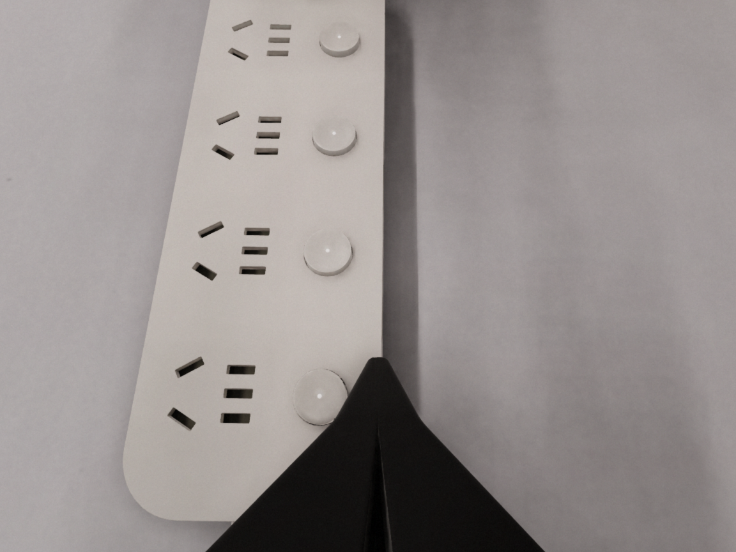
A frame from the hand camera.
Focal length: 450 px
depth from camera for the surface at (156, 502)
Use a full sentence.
Looking through the camera, the surface at (156, 502) is about 0.113 m away.
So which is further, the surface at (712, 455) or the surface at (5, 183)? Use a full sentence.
As for the surface at (712, 455) and the surface at (5, 183), the farther away is the surface at (5, 183).
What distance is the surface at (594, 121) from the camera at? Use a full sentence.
The z-distance from the camera to the surface at (594, 121) is 0.188 m.
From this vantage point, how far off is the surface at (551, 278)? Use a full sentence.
Looking through the camera, the surface at (551, 278) is about 0.164 m away.
